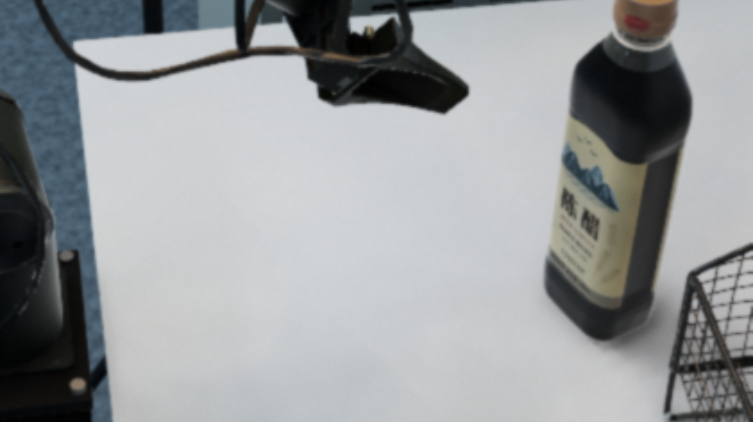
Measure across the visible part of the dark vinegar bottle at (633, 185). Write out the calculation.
True size ≈ 6.8 cm
Endpoints: (558, 175), (675, 192)
Apparent size = √((675 − 558)² + (192 − 175)²) = 118 px
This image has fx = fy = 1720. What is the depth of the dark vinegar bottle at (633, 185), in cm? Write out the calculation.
Depth = focal length × true size / apparent size = 1720 × 6.8 / 118 = 99.1 cm
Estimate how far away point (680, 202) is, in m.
1.12
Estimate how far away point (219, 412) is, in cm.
100.2
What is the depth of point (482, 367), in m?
1.02
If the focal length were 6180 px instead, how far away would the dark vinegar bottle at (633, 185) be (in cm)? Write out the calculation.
Depth = focal length × true size / apparent size = 6180 × 6.8 / 118 = 356.1 cm
